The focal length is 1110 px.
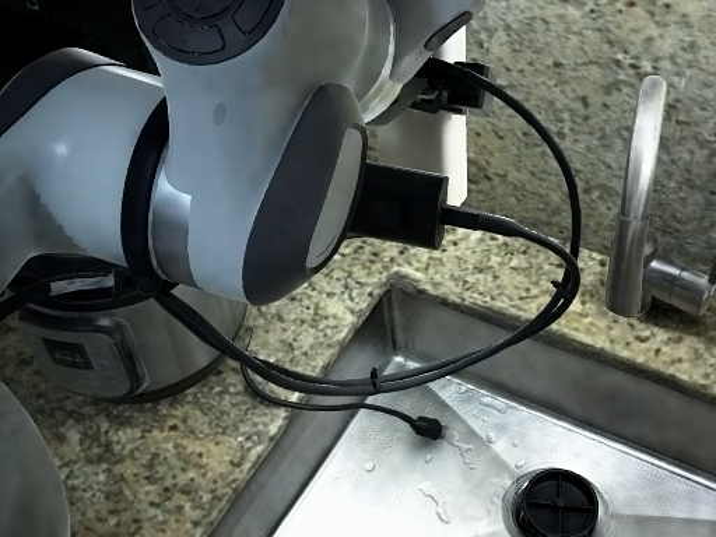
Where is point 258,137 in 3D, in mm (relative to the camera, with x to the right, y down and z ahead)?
(-43, -57, 479)

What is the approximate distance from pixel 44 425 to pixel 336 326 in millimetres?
329

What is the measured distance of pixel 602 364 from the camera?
1.18 m

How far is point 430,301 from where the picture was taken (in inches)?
49.84

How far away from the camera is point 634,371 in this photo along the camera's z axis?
116.0cm

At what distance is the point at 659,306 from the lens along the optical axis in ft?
3.94

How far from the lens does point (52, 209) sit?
1.714 ft

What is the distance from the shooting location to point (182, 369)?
1.13m

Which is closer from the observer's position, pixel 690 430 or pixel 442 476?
pixel 690 430

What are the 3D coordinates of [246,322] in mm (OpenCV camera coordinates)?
(-125, 60, 1238)

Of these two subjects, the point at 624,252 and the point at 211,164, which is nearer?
the point at 211,164

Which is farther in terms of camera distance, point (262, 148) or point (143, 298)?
point (143, 298)

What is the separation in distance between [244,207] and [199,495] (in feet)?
2.19

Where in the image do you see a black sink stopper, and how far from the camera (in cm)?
(561, 497), 120.8 cm

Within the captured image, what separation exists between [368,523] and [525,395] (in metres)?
0.24

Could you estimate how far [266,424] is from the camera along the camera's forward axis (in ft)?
3.76

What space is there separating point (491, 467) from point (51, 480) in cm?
94.9

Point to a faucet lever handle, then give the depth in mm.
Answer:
(695, 297), 1113 mm

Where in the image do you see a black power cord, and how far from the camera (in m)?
(435, 427), 1.274 m

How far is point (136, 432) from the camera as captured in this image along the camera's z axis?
1.15m
